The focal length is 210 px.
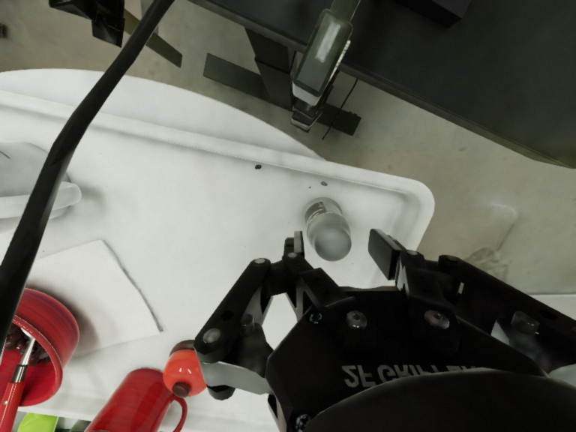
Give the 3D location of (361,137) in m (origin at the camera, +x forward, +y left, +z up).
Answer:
(0.877, -0.310, 0.332)

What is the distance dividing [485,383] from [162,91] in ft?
0.864

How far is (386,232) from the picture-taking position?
0.229m

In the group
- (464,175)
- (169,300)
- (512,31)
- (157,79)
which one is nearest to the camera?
(512,31)

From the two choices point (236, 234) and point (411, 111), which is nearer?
point (236, 234)

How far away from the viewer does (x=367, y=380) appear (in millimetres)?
59

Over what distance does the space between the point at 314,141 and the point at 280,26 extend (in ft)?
2.606

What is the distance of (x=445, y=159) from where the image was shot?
0.897 m

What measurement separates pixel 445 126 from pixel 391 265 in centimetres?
101.6

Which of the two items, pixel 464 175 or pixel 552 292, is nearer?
pixel 464 175

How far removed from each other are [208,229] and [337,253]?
149 mm

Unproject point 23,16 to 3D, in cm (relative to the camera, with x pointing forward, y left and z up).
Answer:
(76.8, 98.2, 74.0)

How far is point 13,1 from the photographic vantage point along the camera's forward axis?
2.473 feet

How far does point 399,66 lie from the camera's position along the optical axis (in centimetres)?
13.4

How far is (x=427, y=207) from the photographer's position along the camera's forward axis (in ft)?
0.636

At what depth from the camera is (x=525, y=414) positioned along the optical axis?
0.029 meters

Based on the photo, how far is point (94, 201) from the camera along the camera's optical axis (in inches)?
8.90
